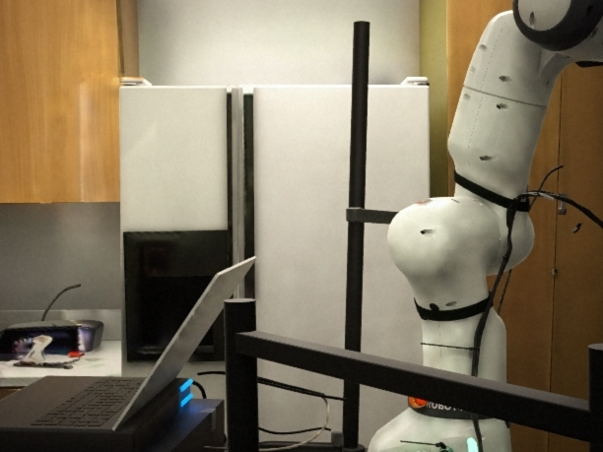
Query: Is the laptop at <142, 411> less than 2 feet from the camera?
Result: No
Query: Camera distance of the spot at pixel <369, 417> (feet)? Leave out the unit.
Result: 8.1
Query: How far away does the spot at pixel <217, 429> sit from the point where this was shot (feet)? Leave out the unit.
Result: 4.8
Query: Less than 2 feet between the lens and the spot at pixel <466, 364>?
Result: No
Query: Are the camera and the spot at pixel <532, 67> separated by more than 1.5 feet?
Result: Yes
